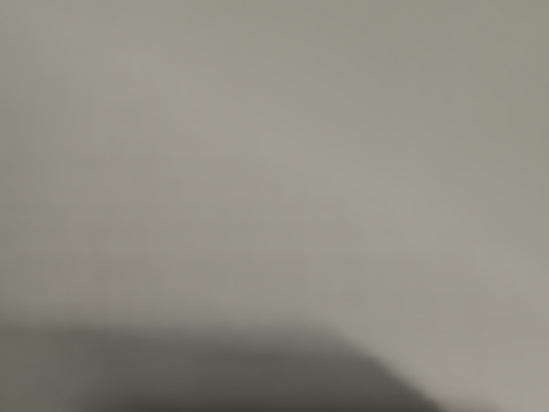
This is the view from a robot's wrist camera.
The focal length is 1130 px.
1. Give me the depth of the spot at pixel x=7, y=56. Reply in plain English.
The depth of the spot at pixel x=7, y=56 is 0.124 metres.
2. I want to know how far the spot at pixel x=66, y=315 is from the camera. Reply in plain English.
From where the picture was taken, the spot at pixel x=66, y=315 is about 0.122 metres away.
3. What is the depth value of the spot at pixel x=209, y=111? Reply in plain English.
Relative to the camera, the spot at pixel x=209, y=111 sits at a depth of 0.124 metres.
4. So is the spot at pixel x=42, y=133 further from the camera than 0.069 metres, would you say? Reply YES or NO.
YES
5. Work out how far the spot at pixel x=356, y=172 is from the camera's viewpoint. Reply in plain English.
From the lens, the spot at pixel x=356, y=172 is about 0.123 metres away.
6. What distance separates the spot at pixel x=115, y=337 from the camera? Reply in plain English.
The scene depth at the spot at pixel x=115, y=337 is 0.122 metres.
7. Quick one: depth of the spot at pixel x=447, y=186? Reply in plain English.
The camera sees the spot at pixel x=447, y=186 at a depth of 0.123 metres.
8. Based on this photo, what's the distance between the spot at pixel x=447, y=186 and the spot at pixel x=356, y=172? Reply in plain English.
Going straight from the spot at pixel x=447, y=186 to the spot at pixel x=356, y=172 covers 0.010 metres.
